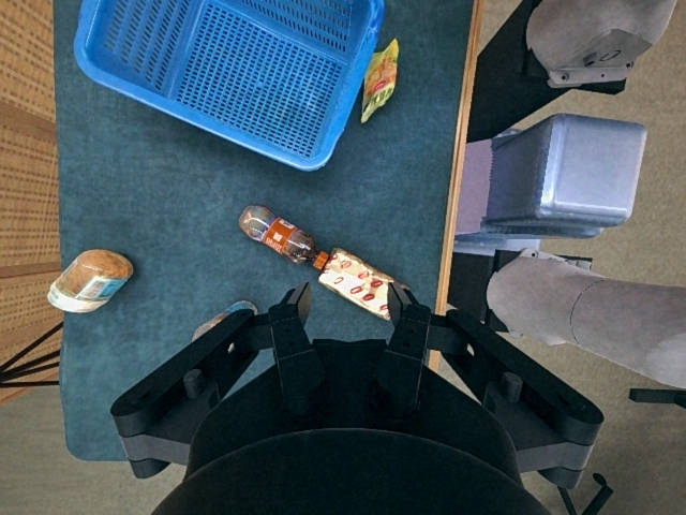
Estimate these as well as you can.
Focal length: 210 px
Between the surface at (377,211) and the gold snack bag at (373,283), how far is it in centimeters? -> 14 centimeters
Which is further into the scene, the jar at (105,269) or the blue basket at (98,64)? -> the jar
Depth to the gold snack bag at (373,283), please. Measure in centimeters. -> 39 centimeters
Checking: how far is the soda bottle at (283,241) from my camera right now in centimeters? -> 35 centimeters
